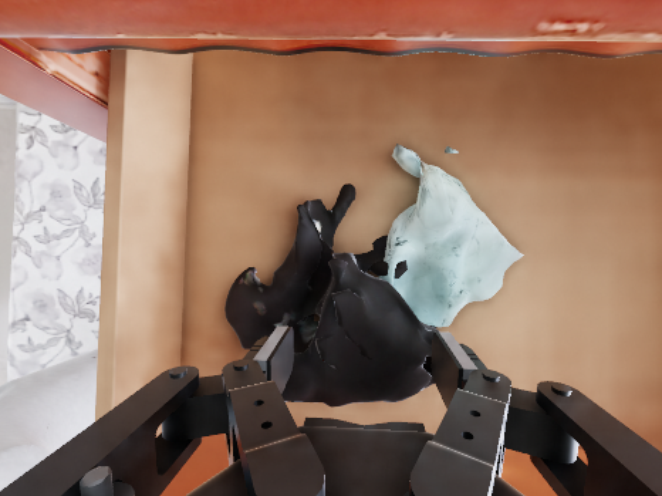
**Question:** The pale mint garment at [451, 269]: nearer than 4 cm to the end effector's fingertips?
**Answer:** no

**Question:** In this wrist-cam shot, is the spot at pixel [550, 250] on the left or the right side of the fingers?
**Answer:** right

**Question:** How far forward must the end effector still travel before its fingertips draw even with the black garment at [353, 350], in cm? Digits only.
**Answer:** 2.4

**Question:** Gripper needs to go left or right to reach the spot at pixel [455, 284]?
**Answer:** right

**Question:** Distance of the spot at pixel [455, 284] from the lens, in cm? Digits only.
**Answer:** 19.8

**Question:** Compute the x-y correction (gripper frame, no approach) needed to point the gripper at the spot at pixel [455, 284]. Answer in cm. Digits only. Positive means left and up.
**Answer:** [-5.9, 1.8]

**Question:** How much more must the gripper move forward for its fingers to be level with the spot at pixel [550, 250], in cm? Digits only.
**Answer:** 8.2

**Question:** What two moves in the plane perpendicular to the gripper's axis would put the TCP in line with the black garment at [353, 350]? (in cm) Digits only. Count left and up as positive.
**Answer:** [0.5, -1.2]

